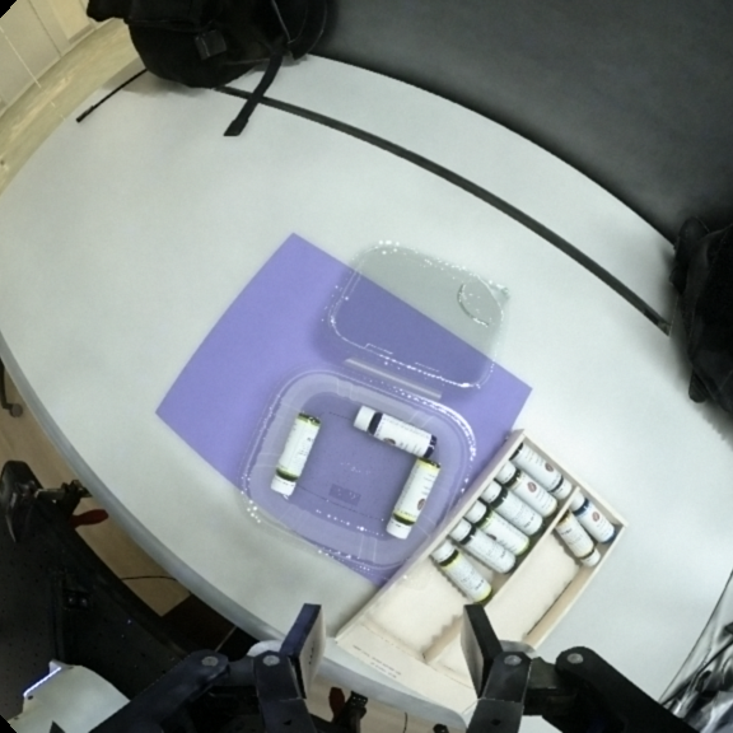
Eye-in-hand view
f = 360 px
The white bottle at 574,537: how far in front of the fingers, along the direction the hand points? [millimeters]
Close to 196 mm.

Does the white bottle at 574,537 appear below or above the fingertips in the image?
The white bottle at 574,537 appears above the fingertips in the image.

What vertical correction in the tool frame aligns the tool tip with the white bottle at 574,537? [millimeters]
You'd move 53 mm down.

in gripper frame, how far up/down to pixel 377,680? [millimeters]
In the end effector's frame, the vertical correction needed to align with pixel 377,680 is 219 mm down.

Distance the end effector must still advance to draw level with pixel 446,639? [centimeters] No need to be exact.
18 cm forward.

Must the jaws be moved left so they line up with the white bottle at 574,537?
No

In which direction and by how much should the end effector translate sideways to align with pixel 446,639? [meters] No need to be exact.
My estimate is 0.05 m to the right.

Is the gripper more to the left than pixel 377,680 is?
No

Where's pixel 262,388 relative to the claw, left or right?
Easy: left.

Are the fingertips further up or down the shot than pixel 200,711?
The fingertips are further up in the shot.

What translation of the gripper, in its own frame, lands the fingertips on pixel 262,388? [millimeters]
It's 134 mm to the left, 105 mm up and 218 mm forward in the gripper's frame.

